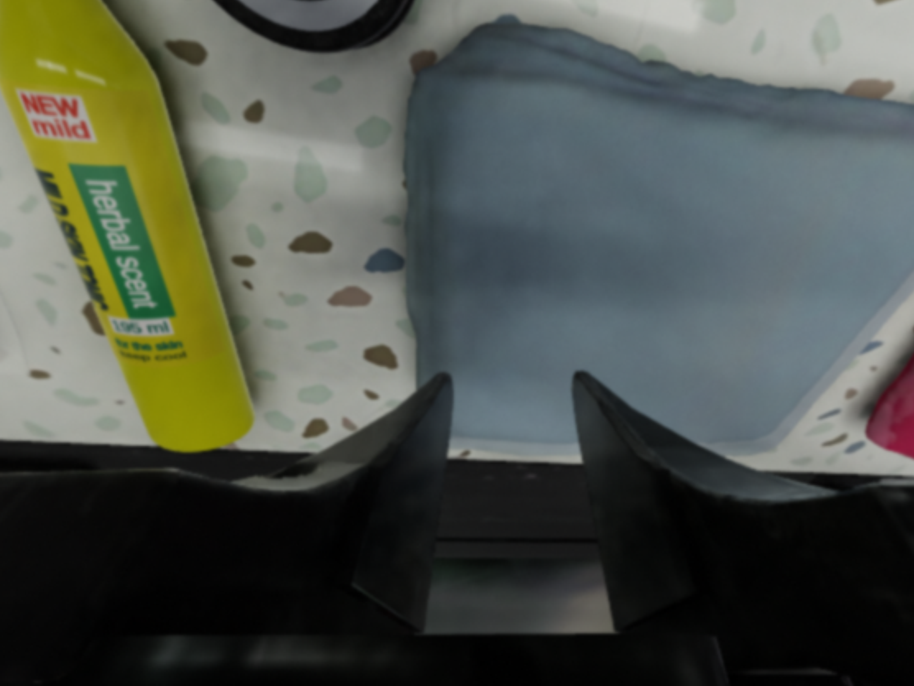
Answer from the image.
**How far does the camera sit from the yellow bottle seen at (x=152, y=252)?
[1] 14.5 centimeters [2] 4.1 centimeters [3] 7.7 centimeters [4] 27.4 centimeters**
1

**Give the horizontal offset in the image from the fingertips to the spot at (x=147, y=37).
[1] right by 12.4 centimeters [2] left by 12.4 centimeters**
2

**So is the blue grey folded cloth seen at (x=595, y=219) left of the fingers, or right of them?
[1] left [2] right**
2

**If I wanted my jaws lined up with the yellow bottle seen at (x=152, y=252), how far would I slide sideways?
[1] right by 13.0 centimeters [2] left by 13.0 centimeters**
2

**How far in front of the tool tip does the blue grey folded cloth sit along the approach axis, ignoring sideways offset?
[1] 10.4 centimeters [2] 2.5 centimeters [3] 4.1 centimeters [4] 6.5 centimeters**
4

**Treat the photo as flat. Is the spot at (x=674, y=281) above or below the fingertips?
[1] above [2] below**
1

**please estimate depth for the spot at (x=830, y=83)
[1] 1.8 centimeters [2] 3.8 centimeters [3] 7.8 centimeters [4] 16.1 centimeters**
4

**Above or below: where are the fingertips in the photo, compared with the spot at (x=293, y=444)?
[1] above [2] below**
1

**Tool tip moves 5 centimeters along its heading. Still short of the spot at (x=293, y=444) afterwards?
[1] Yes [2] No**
2

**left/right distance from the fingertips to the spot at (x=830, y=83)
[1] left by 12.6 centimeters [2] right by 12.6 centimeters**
2

